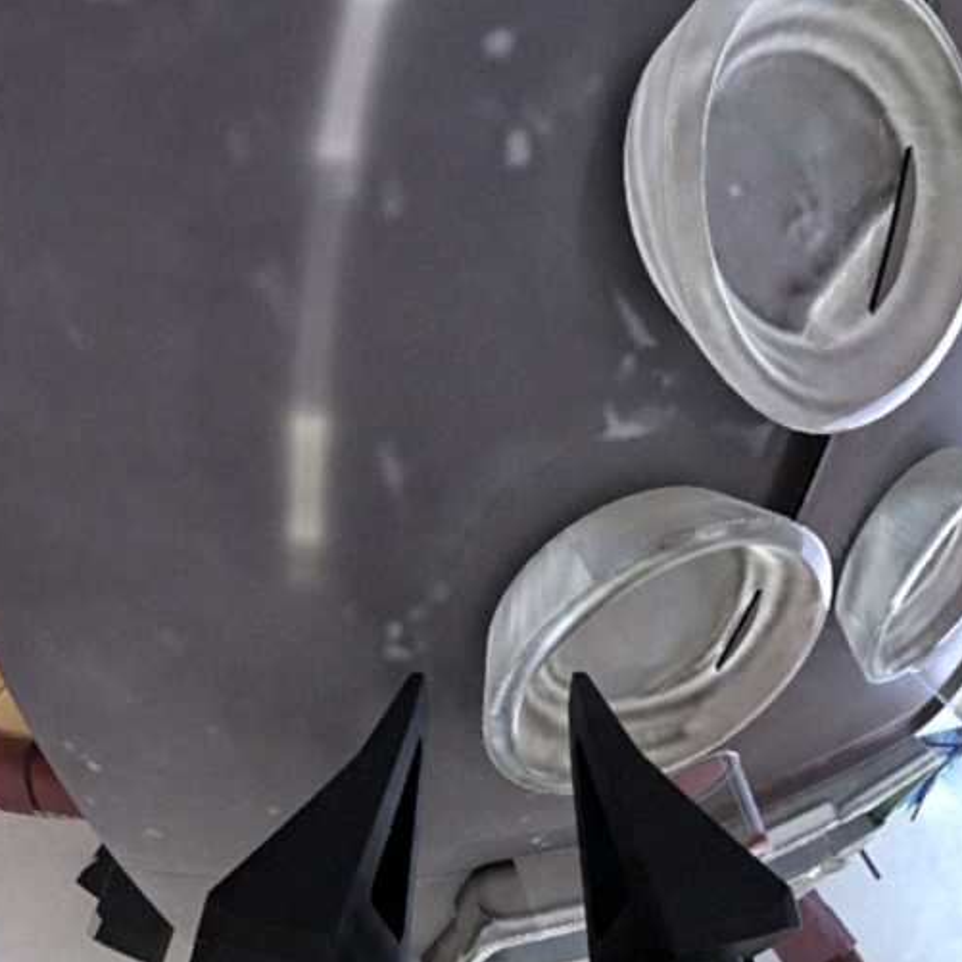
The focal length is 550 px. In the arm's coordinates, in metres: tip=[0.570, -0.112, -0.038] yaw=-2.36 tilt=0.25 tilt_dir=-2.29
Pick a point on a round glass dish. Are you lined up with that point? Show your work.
Round glass dish: at (619, 625)
Where the gripper would land: (488, 656)
Error right in the image ~ 0.040 m
Error up in the image ~ -0.005 m, ignoring height (the point only appears above the landing spot because of the viewpoint)
Image right, in the arm's axes = (cos(yaw), sin(yaw)) = (cos(-2.36), sin(-2.36)) = (-0.710, -0.704)
Image up, in the arm's axes = (-sin(yaw), cos(yaw)) = (0.704, -0.710)
Move = error right * image right + error up * image up = 0.040 * (-0.710, -0.704) + (-0.005) * (0.704, -0.710) = (-0.032, -0.025) m
Goal = tip + move = (0.570, -0.112) + (-0.032, -0.025) = (0.538, -0.137) m
Length of the move = sqrt((-0.032)**2 + (-0.025)**2) = 0.041 m
Lined up (within 0.02 m)? 0.041 >= 0.02, so no
